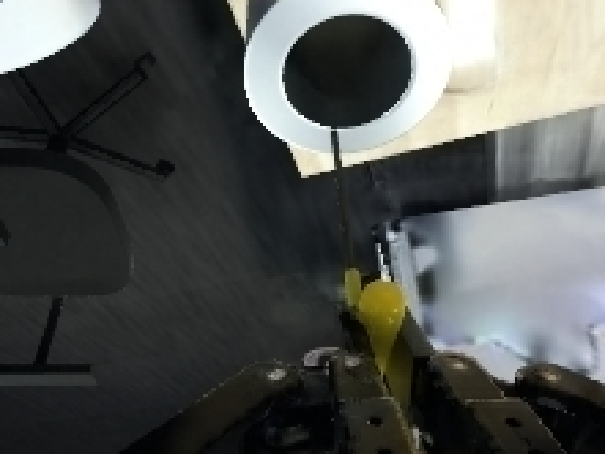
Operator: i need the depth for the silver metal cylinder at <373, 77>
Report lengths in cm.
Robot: Roughly 30.5 centimetres from the viewpoint.
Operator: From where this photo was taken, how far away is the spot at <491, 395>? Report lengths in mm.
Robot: 111 millimetres.
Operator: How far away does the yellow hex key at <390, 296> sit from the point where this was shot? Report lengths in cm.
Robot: Estimated at 14.6 centimetres.
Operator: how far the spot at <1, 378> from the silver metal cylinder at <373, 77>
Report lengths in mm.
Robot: Around 1341 millimetres.
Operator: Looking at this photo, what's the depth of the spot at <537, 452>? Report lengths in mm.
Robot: Looks like 88 millimetres.
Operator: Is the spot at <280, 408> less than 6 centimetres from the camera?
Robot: No
